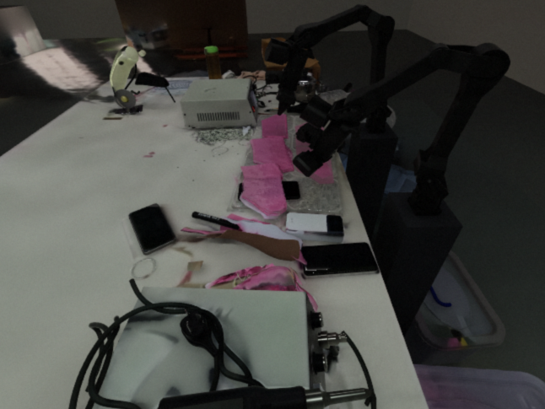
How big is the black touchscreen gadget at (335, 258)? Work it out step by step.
True size ≈ 15.1 cm
Edge pixels: (306, 261), (373, 256)
Size in pixels = √((373 − 306)² + (261 − 256)²) = 67 px
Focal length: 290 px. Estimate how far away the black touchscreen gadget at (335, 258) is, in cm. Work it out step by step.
Distance from the camera = focal length × true size ÷ size in pixels = 290 × 15.1 ÷ 67 = 65.4 cm
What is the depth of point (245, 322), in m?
0.407
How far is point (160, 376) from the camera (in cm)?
35.6
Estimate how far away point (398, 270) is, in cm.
82.2
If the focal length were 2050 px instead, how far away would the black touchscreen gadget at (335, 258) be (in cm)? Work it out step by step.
Distance from the camera = focal length × true size ÷ size in pixels = 2050 × 15.1 ÷ 67 = 462.0 cm
